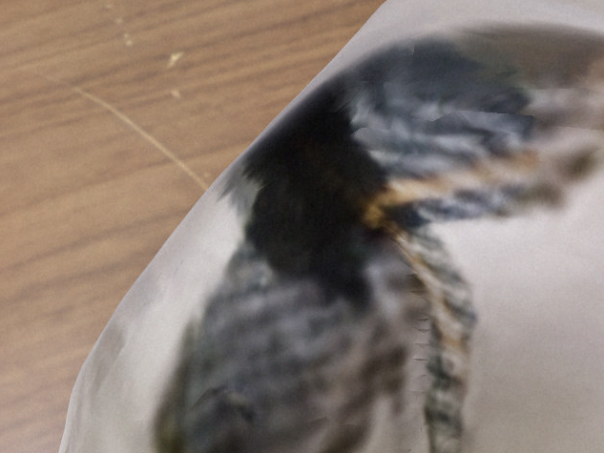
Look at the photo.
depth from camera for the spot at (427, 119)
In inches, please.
5.8 in
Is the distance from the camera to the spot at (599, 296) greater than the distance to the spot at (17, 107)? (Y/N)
N
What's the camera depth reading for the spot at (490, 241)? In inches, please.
5.8 in
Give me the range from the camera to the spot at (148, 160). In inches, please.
9.8 in
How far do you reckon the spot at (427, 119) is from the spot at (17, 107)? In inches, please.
6.1 in
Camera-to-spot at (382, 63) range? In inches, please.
6.2 in
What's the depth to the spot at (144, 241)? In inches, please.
9.5 in
